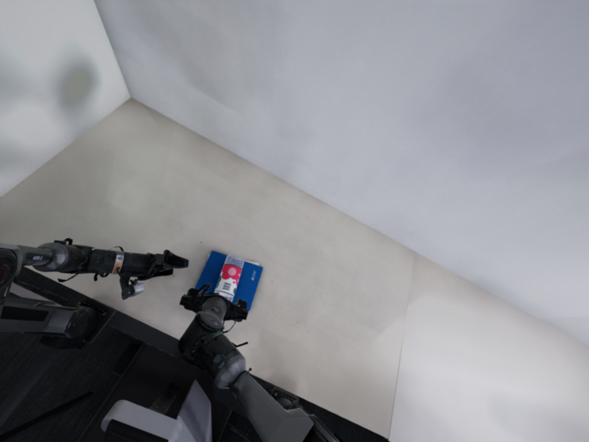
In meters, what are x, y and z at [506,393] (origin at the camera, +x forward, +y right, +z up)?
(0.942, 0.839, -0.684)

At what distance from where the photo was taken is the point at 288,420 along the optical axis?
340 millimetres

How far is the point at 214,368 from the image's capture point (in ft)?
1.26

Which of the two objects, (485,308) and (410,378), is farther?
(485,308)

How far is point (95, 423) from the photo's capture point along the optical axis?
100.4cm

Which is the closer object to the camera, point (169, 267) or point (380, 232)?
point (169, 267)

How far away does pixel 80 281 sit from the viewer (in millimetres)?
700

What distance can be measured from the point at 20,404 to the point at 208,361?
4.657 ft

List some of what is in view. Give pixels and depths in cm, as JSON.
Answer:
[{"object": "water bottle", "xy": [226, 286], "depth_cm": 73.0}]

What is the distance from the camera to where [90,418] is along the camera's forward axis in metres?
1.12

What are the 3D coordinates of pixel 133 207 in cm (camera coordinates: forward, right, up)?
(82.3, -55.8, 4.7)

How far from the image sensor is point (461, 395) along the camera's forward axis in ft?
2.91

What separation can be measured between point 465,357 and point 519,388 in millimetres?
265

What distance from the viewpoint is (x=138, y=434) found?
0.27m

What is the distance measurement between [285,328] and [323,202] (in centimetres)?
53.8

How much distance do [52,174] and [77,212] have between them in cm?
16.9

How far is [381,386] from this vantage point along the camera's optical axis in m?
0.82

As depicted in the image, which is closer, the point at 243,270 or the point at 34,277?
the point at 243,270
